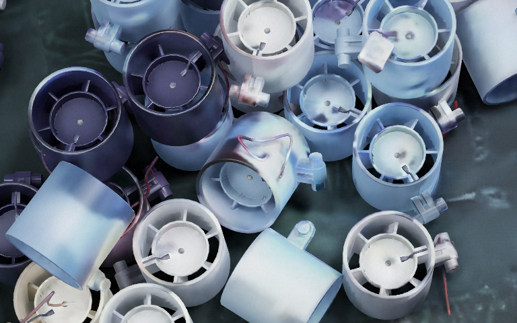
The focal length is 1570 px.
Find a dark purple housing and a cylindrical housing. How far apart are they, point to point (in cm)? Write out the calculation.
Dark purple housing: at (167, 79), depth ≈ 95.9 cm
Cylindrical housing: at (78, 211), depth ≈ 91.4 cm
Difference in the image plane ≈ 9.4 cm
Depth difference = 95.9 - 91.4 = 4.5 cm
Straight-line distance = √(difference in the image plane² + depth difference²) = √(9.4² + 4.5²) = 10.4 cm
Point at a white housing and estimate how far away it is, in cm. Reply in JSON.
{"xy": [169, 238], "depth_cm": 98.6}
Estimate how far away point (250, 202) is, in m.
0.991
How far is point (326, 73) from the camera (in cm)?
100.7
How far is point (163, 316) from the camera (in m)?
0.970
